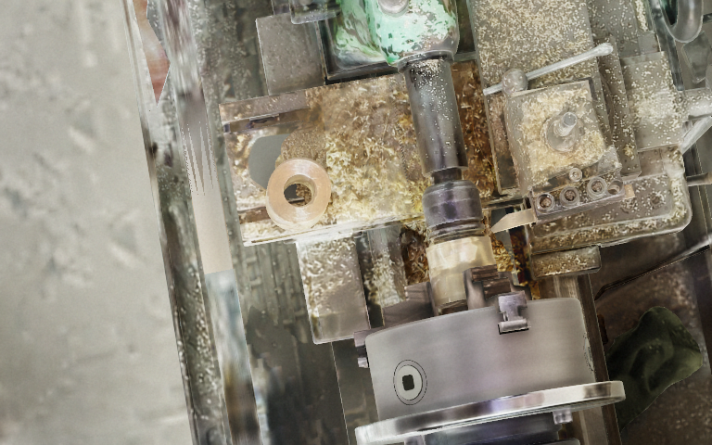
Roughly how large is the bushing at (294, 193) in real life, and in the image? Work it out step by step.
True size ≈ 5.0 cm
Opposite edges: (267, 184), (327, 204)
Size in pixels = √((327 − 267)² + (204 − 184)²) = 63 px
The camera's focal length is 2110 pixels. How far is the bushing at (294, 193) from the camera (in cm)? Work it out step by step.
Distance = focal length × true size ÷ size in pixels = 2110 × 5.0 ÷ 63 = 167.5 cm
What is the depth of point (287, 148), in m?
1.73
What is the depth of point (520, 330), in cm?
155.7
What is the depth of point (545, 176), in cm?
161.8
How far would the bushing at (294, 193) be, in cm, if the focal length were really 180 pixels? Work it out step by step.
Distance = focal length × true size ÷ size in pixels = 180 × 5.0 ÷ 63 = 14.3 cm
